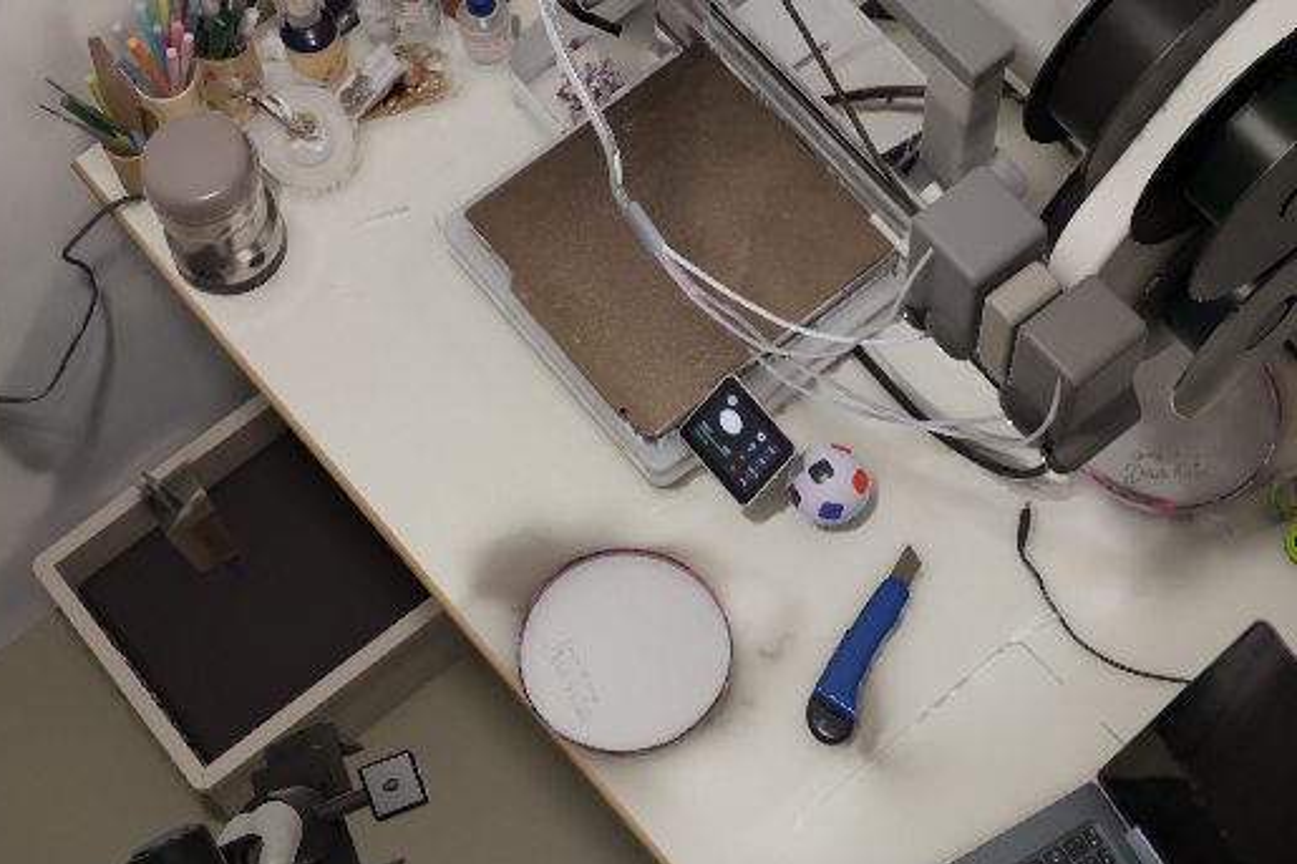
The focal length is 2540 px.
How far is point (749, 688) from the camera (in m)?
2.045
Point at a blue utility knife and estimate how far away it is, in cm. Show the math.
Pixel: (849, 656)
Edge pixels: (819, 742), (891, 569)
Size in the image = sqrt((891 - 819)^2 + (742 - 569)^2) = 187 px
Physical size: about 15.8 cm
Distance = focal length * physical size / size in the image = 2540 * 15.8 / 187 = 214.6 cm
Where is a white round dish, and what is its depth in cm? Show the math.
Pixel: (618, 678)
Edge pixels: (519, 652), (732, 652)
Size in the image = 732 - 519 = 213 px
Physical size: about 17.3 cm
Distance = focal length * physical size / size in the image = 2540 * 17.3 / 213 = 206.3 cm
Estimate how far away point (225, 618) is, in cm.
275.4
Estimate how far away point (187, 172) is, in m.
2.090
